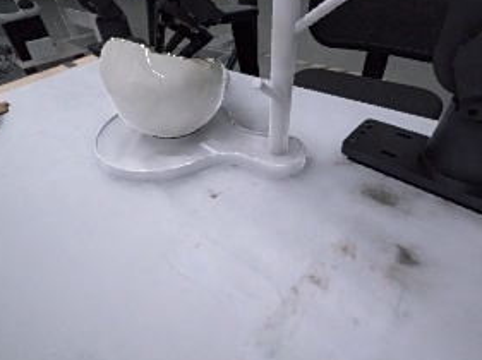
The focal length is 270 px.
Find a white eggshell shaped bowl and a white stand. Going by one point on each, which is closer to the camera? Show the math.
White eggshell shaped bowl: pixel (180, 91), depth ≈ 25.2 cm
White stand: pixel (132, 156), depth ≈ 29.3 cm
Depths: 25.2 < 29.3
Closer: white eggshell shaped bowl
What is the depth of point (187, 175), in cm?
28.2
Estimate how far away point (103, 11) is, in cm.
48.7
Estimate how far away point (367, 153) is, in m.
0.265
